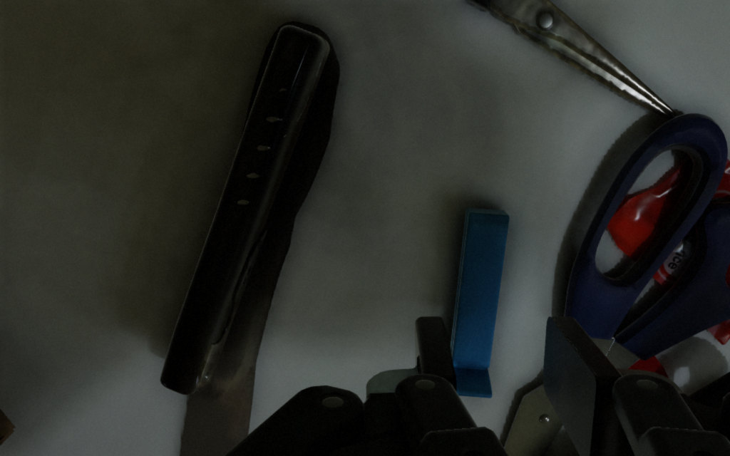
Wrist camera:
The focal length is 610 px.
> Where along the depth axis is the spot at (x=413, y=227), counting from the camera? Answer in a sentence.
From where the picture was taken, the spot at (x=413, y=227) is about 206 mm away.
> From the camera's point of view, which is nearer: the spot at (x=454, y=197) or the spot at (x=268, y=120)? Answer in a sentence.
Checking the spot at (x=454, y=197) against the spot at (x=268, y=120), the one with less depth is the spot at (x=268, y=120).
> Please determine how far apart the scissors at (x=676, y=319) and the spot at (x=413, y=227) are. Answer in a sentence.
Measured in 3D, the distance from the scissors at (x=676, y=319) to the spot at (x=413, y=227) is 92 mm.
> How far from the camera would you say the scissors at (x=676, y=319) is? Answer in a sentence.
The scissors at (x=676, y=319) appear at a camera distance of 202 mm.
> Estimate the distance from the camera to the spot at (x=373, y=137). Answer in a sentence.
The photo places the spot at (x=373, y=137) at a depth of 199 mm.
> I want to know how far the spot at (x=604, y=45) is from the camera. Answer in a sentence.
In this image, the depth of the spot at (x=604, y=45) is roughly 190 mm.
